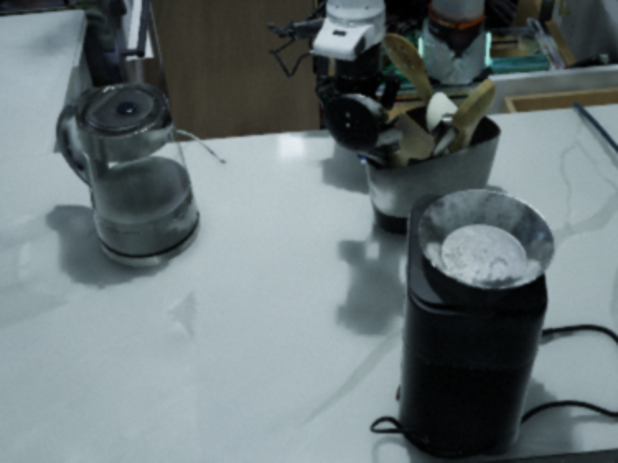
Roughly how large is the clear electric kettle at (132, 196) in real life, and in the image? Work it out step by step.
Actual size ≈ 25.4 cm
Edge pixels: (103, 87), (149, 256)
Size in pixels = √((149 - 103)² + (256 - 87)²) = 175 px
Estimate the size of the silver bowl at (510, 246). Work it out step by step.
Actual size ≈ 13.7 cm
Edge pixels: (418, 238), (555, 238)
Size in pixels = 555 - 418 = 137 px
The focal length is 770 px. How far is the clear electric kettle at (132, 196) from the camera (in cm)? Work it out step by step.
Distance = focal length × actual size / size in pixels = 770 × 25.4 / 175 = 111.8 cm
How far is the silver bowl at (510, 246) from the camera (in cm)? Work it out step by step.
Distance = focal length × actual size / size in pixels = 770 × 13.7 / 137 = 77.0 cm
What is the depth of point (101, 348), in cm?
104.1
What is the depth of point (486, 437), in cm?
87.5
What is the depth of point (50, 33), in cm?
168.2
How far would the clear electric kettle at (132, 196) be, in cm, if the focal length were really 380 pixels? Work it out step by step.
Distance = focal length × actual size / size in pixels = 380 × 25.4 / 175 = 55.2 cm
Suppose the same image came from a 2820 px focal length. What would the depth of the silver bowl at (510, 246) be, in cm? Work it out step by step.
Distance = focal length × actual size / size in pixels = 2820 × 13.7 / 137 = 282.0 cm
